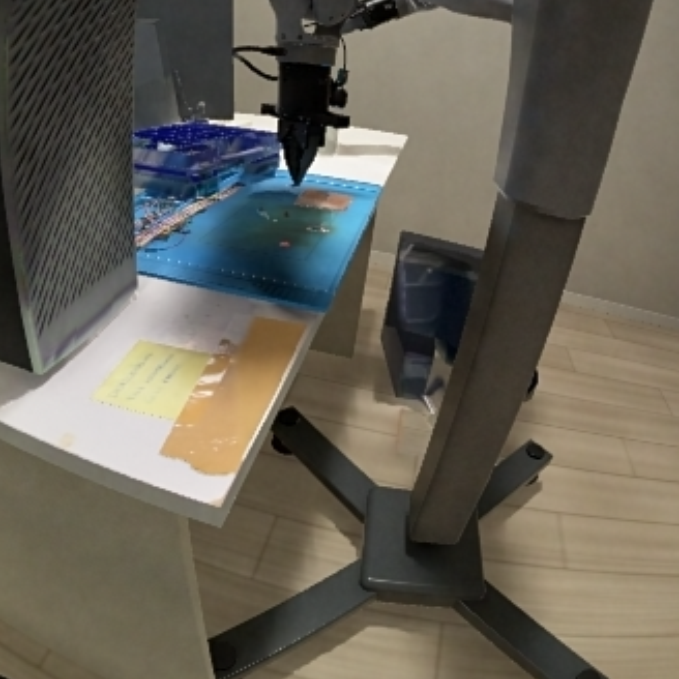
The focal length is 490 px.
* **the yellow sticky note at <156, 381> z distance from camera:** 0.30 m
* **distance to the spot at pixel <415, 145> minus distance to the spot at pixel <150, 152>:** 1.68 m
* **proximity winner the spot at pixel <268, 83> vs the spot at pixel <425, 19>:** The spot at pixel <425, 19>
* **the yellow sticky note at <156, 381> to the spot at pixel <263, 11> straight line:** 2.39 m
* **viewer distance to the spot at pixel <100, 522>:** 0.38 m
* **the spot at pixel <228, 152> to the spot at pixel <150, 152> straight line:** 0.15 m
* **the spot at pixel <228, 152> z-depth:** 0.70 m
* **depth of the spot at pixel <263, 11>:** 2.03 m
